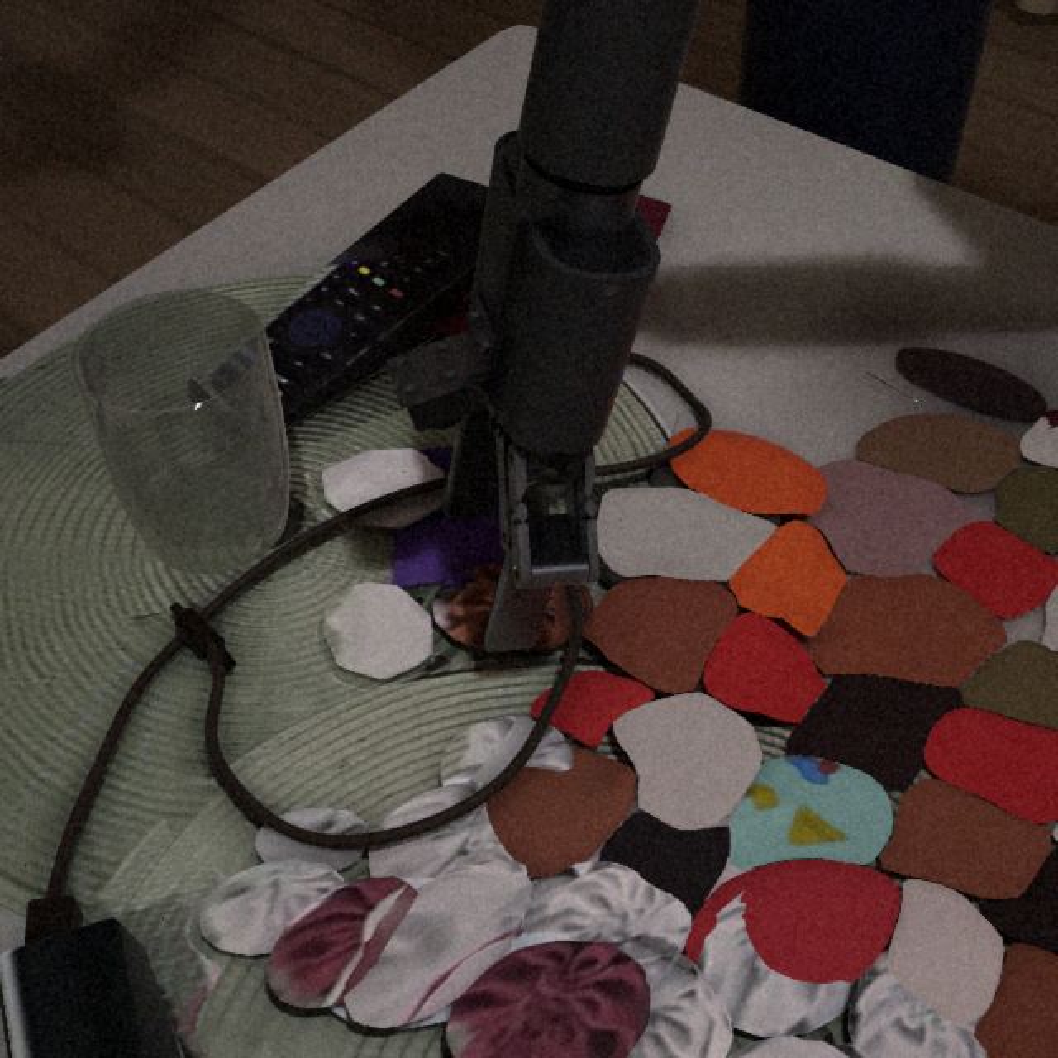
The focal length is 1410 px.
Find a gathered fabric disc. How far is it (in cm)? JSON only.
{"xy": [762, 999], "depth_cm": 50.1}
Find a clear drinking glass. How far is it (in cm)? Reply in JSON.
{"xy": [184, 357], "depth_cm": 65.7}
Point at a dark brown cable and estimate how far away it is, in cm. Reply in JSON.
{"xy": [209, 637], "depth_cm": 62.0}
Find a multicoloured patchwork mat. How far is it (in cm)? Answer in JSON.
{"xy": [690, 734], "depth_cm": 57.5}
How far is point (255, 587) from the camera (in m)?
0.657
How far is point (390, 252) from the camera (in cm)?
78.5
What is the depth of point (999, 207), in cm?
84.8
